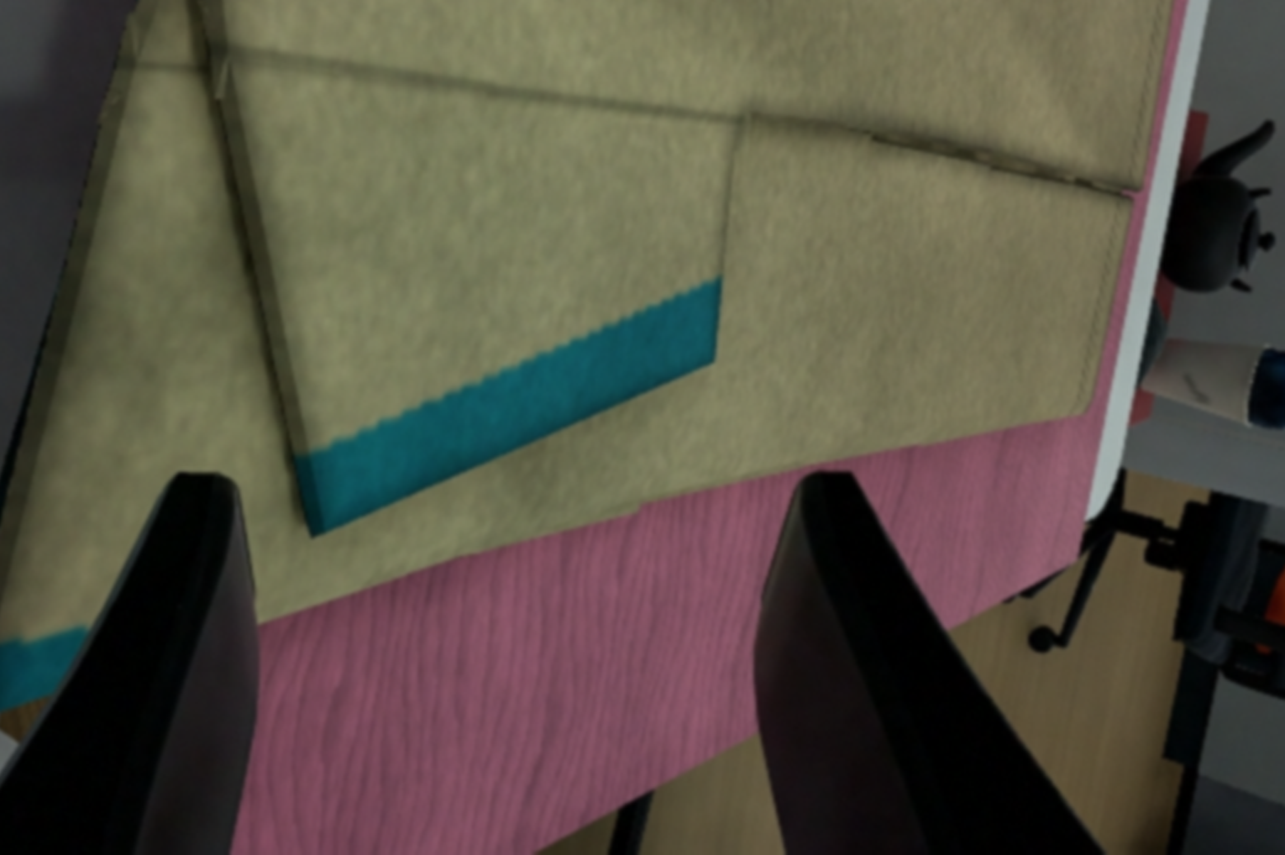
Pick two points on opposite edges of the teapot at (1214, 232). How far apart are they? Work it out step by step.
True span ~ 15.8 cm
Edges: (1202, 293), (1232, 143)
Span in pixels = sqrt((1232 - 1202)**2 + (293 - 143)**2) = 153 px
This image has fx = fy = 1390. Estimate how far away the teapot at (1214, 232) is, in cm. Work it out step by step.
Distance from the camera = focal length * true span / span in pixels = 1390 * 15.8 / 153 = 143.5 cm
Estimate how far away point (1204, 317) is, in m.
1.648
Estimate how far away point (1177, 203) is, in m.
1.431
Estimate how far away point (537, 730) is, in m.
0.273
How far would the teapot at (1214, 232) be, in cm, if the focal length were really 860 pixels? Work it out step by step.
Distance from the camera = focal length * true span / span in pixels = 860 * 15.8 / 153 = 88.8 cm
